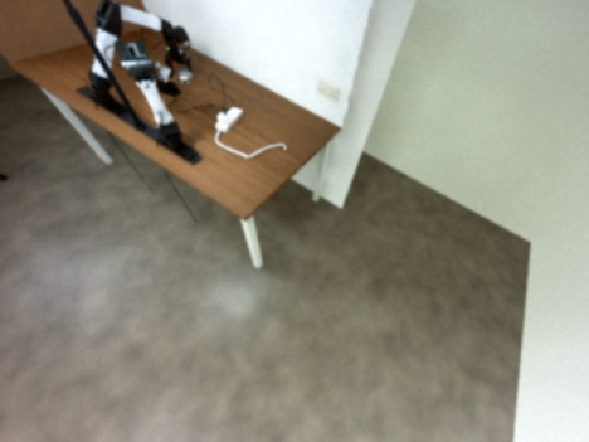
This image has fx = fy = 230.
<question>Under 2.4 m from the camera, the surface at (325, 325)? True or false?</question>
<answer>true</answer>
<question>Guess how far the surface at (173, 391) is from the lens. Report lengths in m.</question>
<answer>Depth: 1.40 m.</answer>
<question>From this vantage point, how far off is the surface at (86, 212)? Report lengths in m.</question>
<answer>It's about 2.00 m away.</answer>
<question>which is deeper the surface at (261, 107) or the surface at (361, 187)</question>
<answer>The surface at (361, 187) is the farther one.</answer>
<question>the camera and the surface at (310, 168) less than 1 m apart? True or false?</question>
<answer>false</answer>
